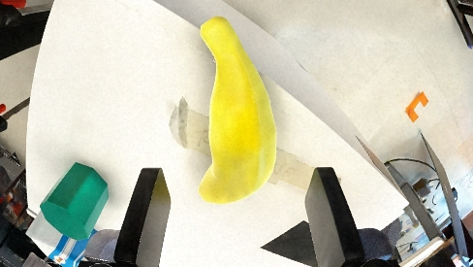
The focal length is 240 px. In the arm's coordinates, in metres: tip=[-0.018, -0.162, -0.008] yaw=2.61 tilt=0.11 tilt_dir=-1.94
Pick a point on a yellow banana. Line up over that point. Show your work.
Yellow banana: at (242, 167)
Spot straight below the gripper: (237, 160)
Gap right in the image ~ 0.002 m
Gap up in the image ~ -0.003 m
Image right, in the arm's axes = (cos(yaw), sin(yaw)) = (cos(2.61), sin(2.61)) = (-0.862, 0.507)
Image up, in the arm's axes = (-sin(yaw), cos(yaw)) = (-0.507, -0.862)
Move = gap right * image right + gap up * image up = 0.002 * (-0.862, 0.507) + (-0.003) * (-0.507, -0.862) = (0.000, 0.004) m
New position = tip + move = (-0.018, -0.162) + (0.000, 0.004) = (-0.018, -0.158) m
Length of the move = sqrt(0.000**2 + 0.004**2) = 0.004 m
Lined up before the move (within 0.02 m)? 0.004 < 0.02, so yes
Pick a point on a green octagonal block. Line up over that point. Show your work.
Green octagonal block: at (85, 189)
Spot straight below the gripper: (237, 160)
Gap right in the image ~ -0.097 m
Gap up in the image ~ -0.038 m
Image right, in the arm's axes = (cos(yaw), sin(yaw)) = (cos(2.61), sin(2.61)) = (-0.862, 0.507)
Image up, in the arm's axes = (-sin(yaw), cos(yaw)) = (-0.507, -0.862)
Move = gap right * image right + gap up * image up = -0.097 * (-0.862, 0.507) + (-0.038) * (-0.507, -0.862) = (0.103, -0.016) m
New position = tip + move = (-0.018, -0.162) + (0.103, -0.016) = (0.085, -0.178) m
Length of the move = sqrt(0.103**2 + (-0.016)**2) = 0.104 m
Lined up before the move (within 0.02 m)? 0.104 >= 0.02, so no
